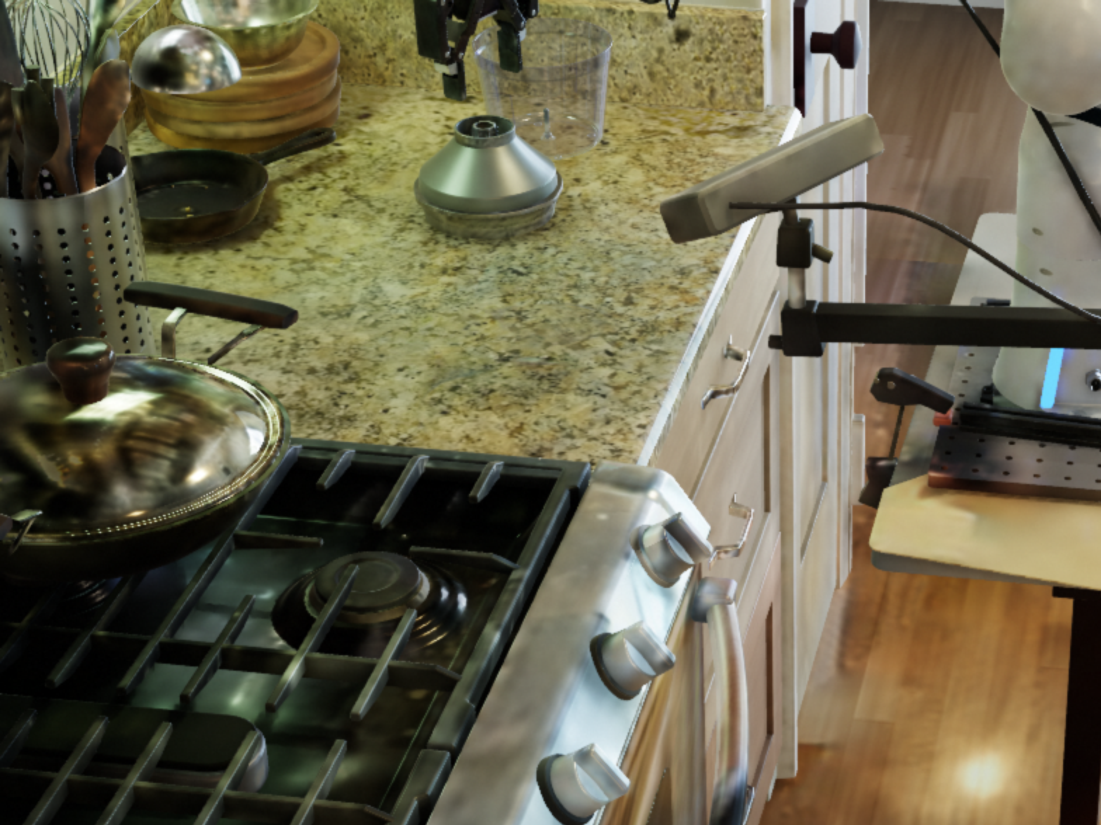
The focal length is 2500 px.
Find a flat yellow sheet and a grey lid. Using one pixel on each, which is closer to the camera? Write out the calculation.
Flat yellow sheet: at (993, 524), depth: about 200.7 cm
Grey lid: at (466, 198), depth: about 226.9 cm
Compare the depths: 200.7 < 226.9
Closer to the camera: flat yellow sheet
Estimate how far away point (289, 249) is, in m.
2.269
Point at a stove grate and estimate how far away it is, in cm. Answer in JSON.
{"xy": [211, 808], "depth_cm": 153.2}
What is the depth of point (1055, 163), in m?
2.033
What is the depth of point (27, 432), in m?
1.722
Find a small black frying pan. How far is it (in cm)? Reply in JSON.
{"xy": [180, 201], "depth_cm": 233.9}
